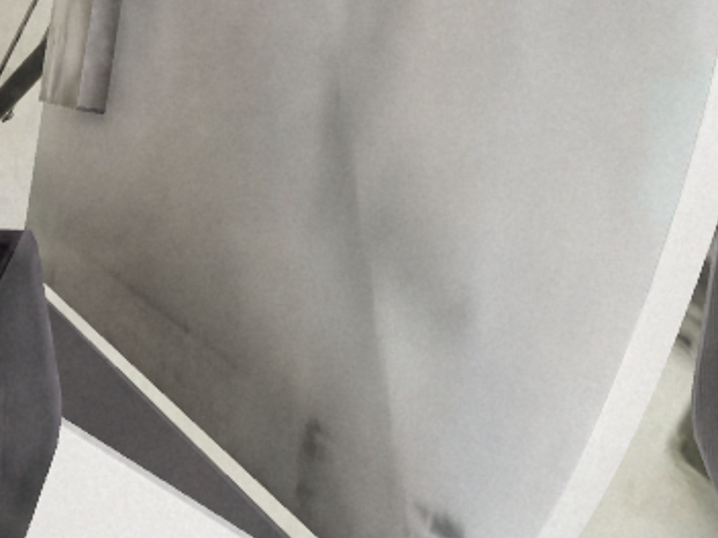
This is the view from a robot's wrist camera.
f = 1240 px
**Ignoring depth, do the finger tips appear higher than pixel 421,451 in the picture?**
Yes.

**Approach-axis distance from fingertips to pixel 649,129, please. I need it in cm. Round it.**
9cm.

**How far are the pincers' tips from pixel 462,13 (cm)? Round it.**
16cm.

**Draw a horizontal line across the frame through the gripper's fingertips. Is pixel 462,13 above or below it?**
Above.

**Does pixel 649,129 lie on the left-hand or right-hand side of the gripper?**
Right.

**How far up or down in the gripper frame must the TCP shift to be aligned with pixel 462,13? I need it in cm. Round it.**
Down 3cm.

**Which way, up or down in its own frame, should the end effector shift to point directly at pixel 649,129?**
Down.

